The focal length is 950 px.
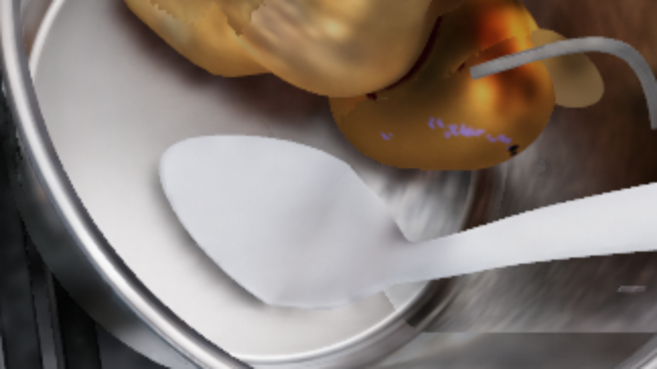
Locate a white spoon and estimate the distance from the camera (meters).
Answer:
(238, 187), 0.154 meters

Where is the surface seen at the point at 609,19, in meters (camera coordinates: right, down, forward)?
(0.041, -0.025, 0.147)

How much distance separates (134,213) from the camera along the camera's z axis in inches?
6.03

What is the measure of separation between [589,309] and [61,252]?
68 millimetres

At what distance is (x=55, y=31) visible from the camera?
153 mm

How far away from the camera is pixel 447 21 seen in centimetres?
14.5

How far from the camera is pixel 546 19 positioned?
16.0 cm

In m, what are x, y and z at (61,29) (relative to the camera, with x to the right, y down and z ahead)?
(-0.044, -0.026, 0.153)

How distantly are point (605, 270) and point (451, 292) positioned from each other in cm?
4.0

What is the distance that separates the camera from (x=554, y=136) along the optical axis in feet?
0.527

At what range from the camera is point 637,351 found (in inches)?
4.26

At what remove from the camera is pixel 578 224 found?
12.5 cm

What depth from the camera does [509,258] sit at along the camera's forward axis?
0.432 feet

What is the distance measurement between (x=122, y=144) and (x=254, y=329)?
0.037 m
